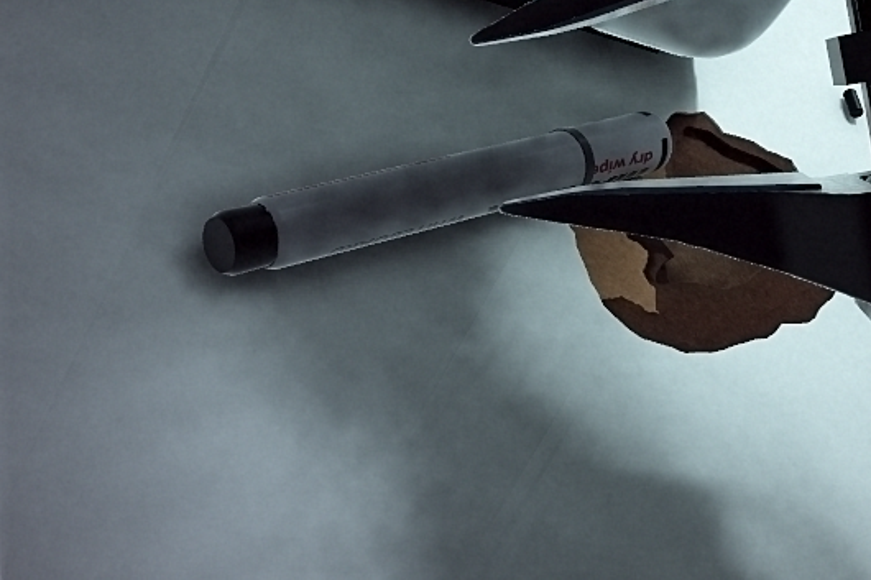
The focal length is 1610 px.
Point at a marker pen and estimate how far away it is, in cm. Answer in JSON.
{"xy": [483, 183], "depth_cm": 37.2}
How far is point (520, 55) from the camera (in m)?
0.437
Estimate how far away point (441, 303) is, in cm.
36.1
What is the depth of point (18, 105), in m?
0.338
